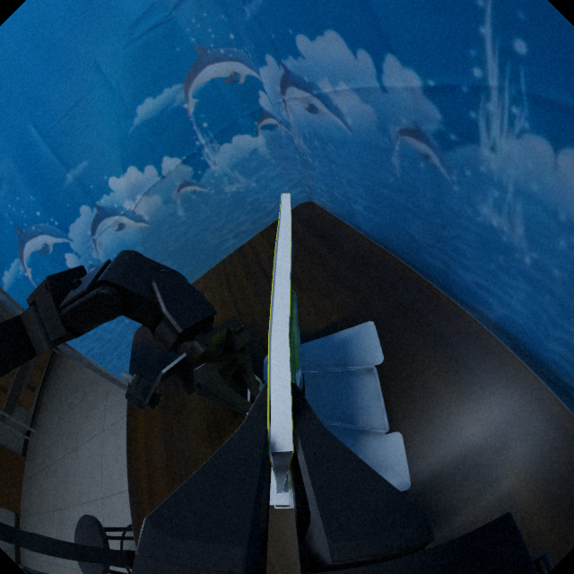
which nearer the point at (250, 424) vs the point at (441, 511): point at (250, 424)
the yellow book seen at (280, 386) depth value (centimeters): 7.7
depth at the point at (358, 393) (centimeters): 27.5
